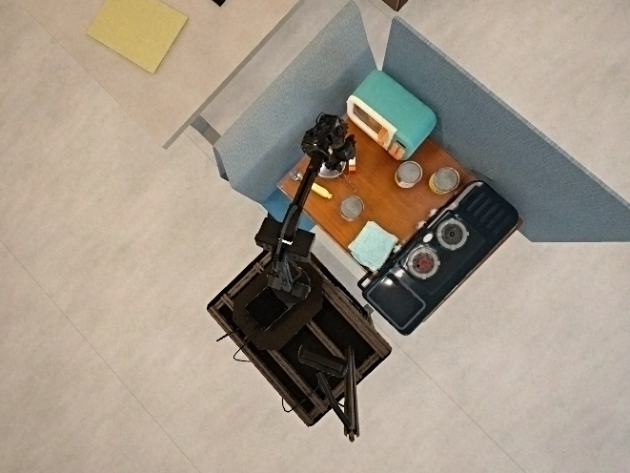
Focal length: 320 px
The light aqua folded cloth at (369, 251) sits deeper in the scene than the spot at pixel (543, 141), by 32.0 centimeters.
Between the light aqua folded cloth at (369, 251) and the black stove at (405, 286), the distance is 14.0 centimeters.
From where the picture was taken, the black stove at (405, 286) is about 88.4 centimeters away.
